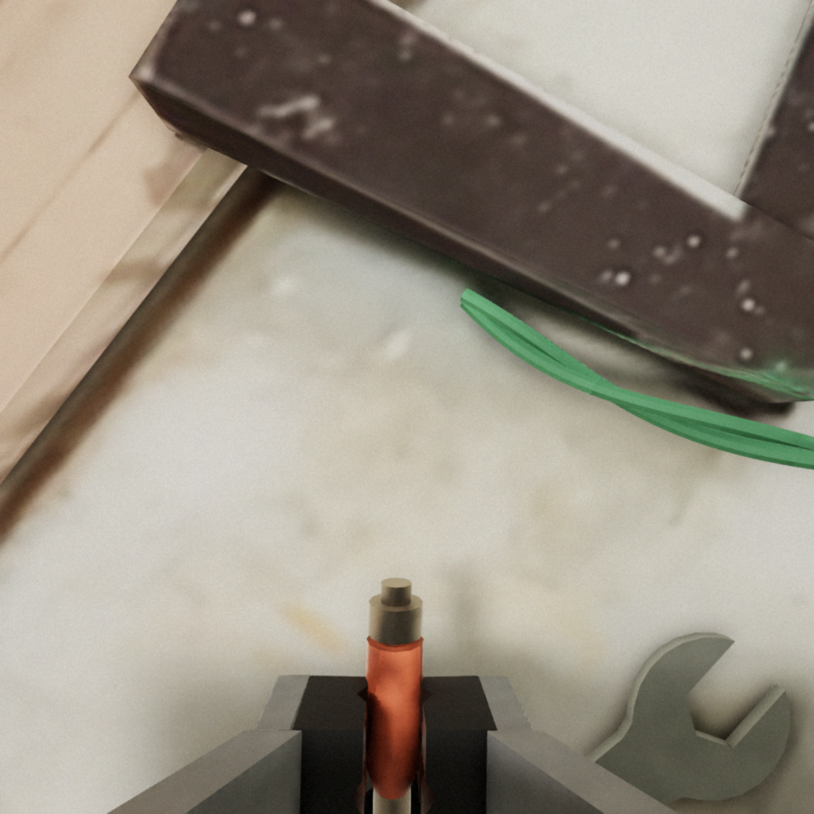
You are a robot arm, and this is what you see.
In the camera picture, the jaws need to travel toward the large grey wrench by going down.
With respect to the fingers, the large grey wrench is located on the right.
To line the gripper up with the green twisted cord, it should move 32 mm right and 67 mm up.
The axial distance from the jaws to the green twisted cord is 29 mm.
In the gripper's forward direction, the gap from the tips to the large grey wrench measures 37 mm.
